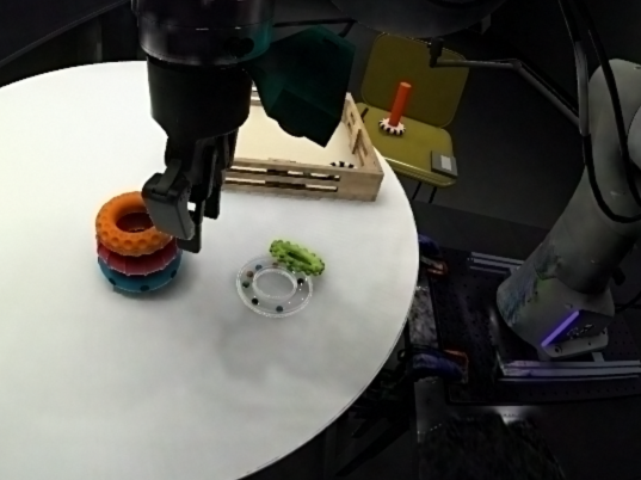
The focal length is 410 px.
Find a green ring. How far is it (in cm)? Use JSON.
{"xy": [275, 246], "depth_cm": 45.9}
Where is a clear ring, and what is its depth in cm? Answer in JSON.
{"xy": [275, 303], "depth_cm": 40.7}
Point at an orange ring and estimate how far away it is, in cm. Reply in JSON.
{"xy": [108, 221], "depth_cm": 38.1}
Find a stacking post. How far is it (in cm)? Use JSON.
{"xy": [401, 96], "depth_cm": 143.0}
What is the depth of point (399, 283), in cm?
48.5
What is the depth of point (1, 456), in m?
0.23
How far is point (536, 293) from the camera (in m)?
0.48
